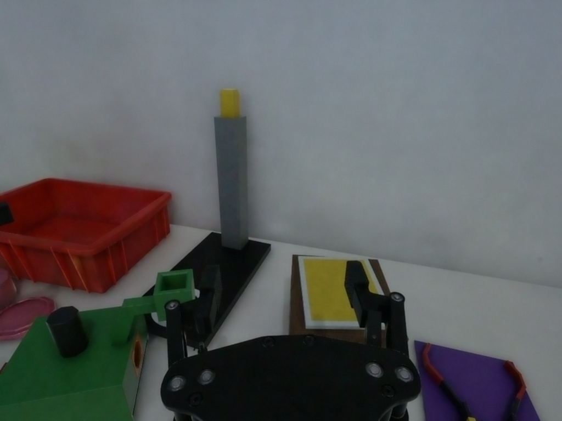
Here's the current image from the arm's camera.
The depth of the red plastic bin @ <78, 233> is 49.8 cm.
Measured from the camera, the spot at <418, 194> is 41.5 cm away.
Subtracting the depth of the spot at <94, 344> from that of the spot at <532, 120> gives 9.2 cm.
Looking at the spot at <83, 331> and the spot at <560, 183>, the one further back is the spot at <560, 183>.
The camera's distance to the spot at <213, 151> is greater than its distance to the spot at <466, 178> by 7.4 cm.
